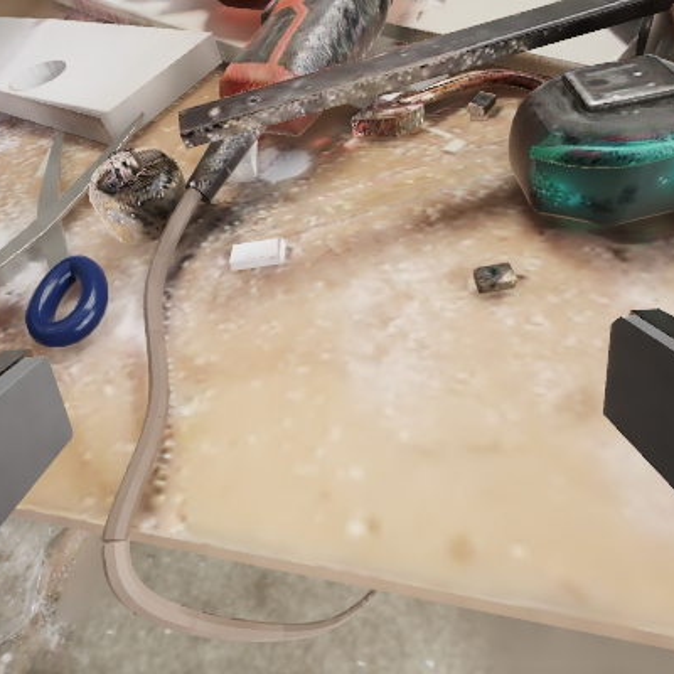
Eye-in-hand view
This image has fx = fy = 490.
Must the jaws be moved left so they line up with the white panel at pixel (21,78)?
Answer: yep
Is the gripper pointing at the black metal bar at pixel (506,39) tightly enough, meaning within 4.1 centimetres?
Answer: nope
Looking at the wrist camera feed, what's the up/down separation between the spot at pixel (120,96) and the gripper's pointing line?
Answer: up: 5 centimetres
Q: lateral offset of the spot at pixel (120,96) from the end effector's fingertips.
Answer: left: 11 centimetres
